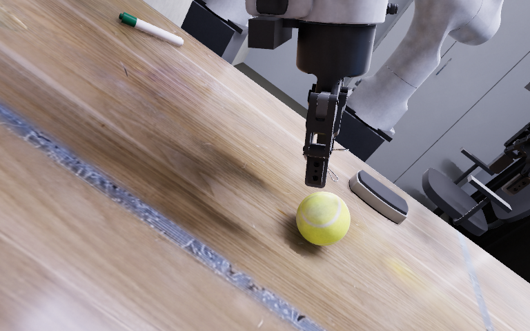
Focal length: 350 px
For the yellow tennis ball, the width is 0.064 m.
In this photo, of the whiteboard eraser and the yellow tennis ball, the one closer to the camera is the yellow tennis ball.
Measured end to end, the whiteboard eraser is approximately 0.115 m.
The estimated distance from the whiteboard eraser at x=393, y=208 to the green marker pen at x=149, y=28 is 0.531 m.
